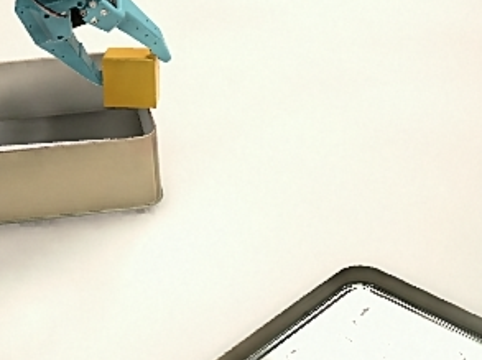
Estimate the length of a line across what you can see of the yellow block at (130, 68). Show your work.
Real span ≈ 4.4 cm
Edges: (130, 48), (130, 106)
Span in pixels = 106 - 48 = 58 px
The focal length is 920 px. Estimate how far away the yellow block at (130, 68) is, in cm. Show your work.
Depth = focal length * real span / span in pixels = 920 * 4.4 / 58 = 69.8 cm
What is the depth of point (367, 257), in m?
0.624
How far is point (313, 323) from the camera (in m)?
0.564
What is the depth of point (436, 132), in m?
0.777
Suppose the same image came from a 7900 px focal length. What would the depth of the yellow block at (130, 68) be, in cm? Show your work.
Depth = focal length * real span / span in pixels = 7900 * 4.4 / 58 = 599.3 cm
